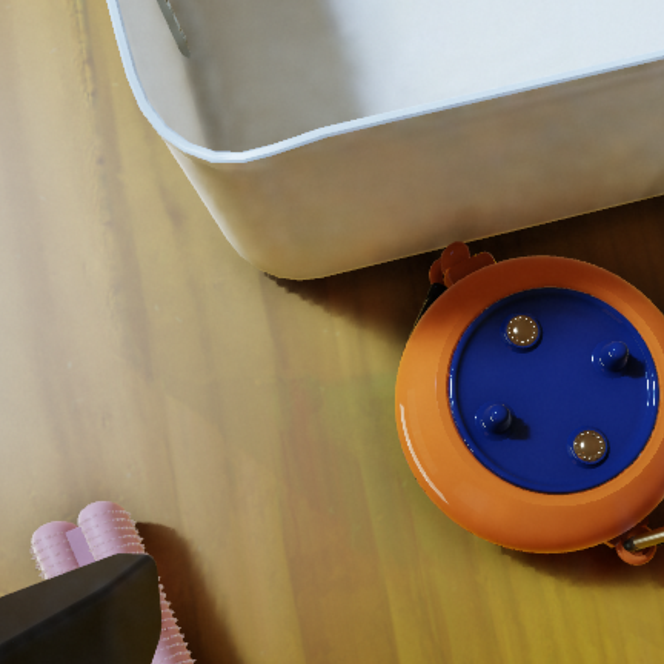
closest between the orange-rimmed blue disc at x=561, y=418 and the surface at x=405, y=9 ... The orange-rimmed blue disc at x=561, y=418.
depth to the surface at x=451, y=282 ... 10.5 inches.
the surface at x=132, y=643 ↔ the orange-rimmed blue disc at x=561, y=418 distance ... 6.3 inches.
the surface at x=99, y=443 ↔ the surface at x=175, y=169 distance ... 3.4 inches.
